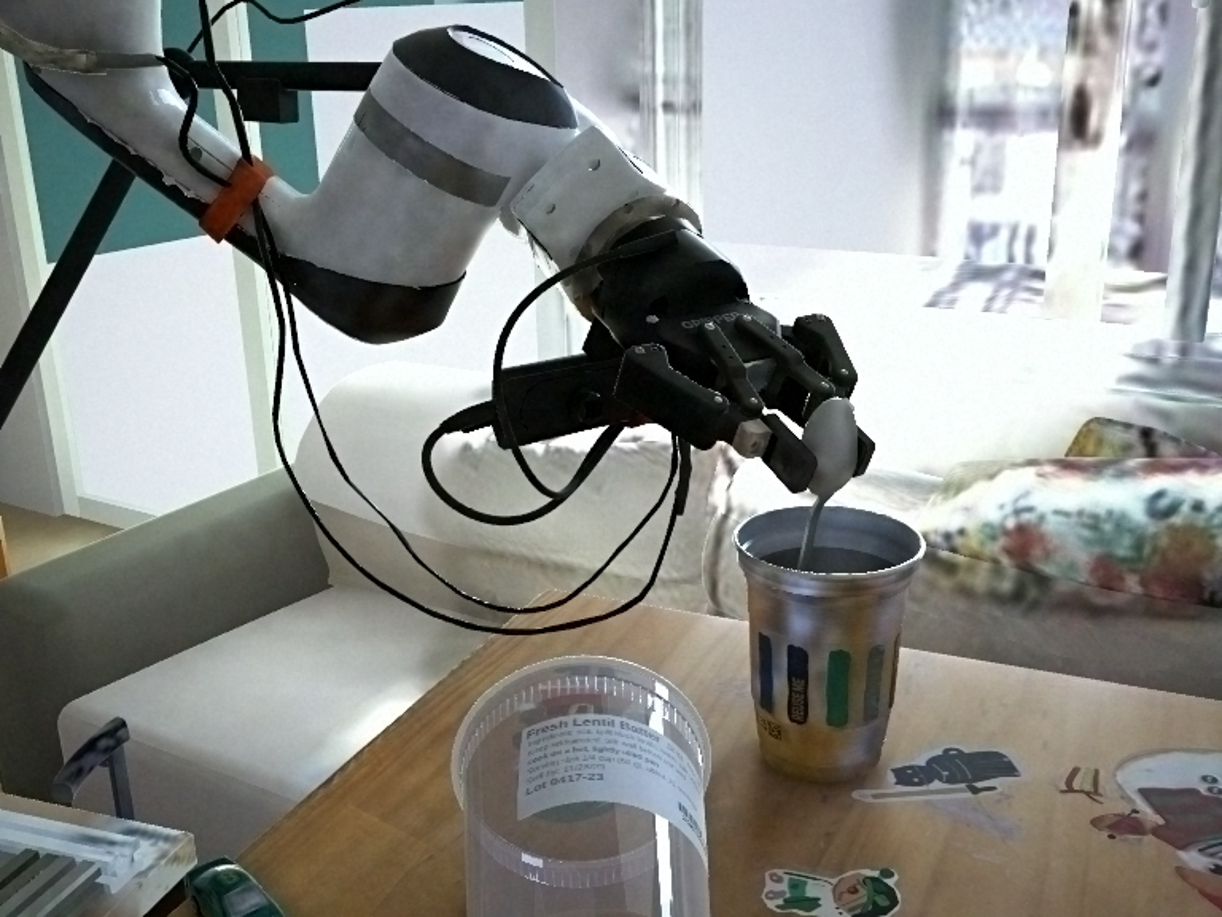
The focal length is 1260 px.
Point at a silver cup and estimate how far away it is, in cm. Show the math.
Location: (810, 726)
Edges: (781, 771), (836, 506)
Apparent size = √((836 − 781)² + (771 − 506)²) = 271 px
Real size ≈ 14.5 cm
Depth = focal length × real size / apparent size = 1260 × 14.5 / 271 = 67.4 cm
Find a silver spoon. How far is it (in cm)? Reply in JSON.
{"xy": [836, 464], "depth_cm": 60.9}
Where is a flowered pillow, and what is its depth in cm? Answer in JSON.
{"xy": [1014, 500], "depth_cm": 175.2}
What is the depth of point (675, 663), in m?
0.783
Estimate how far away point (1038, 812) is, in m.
0.626
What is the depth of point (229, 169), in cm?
69.4
